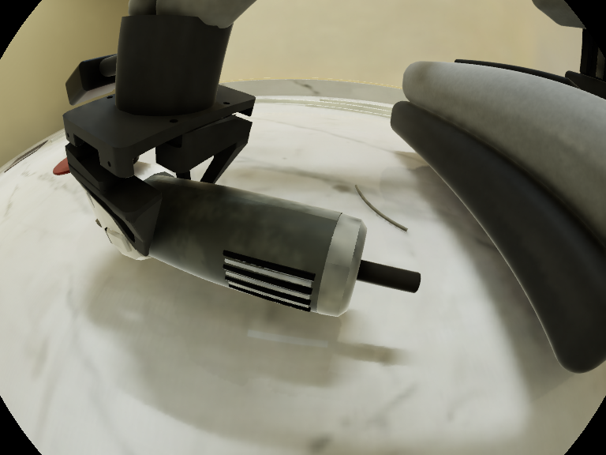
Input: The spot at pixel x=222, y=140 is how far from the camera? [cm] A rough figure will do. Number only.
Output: 13
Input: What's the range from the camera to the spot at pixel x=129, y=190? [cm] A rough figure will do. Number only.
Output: 9
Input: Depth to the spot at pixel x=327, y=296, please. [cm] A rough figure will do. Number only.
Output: 10
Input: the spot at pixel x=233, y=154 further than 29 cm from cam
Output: No
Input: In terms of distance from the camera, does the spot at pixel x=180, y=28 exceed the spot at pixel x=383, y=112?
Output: No
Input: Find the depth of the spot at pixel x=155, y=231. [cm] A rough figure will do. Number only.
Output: 13
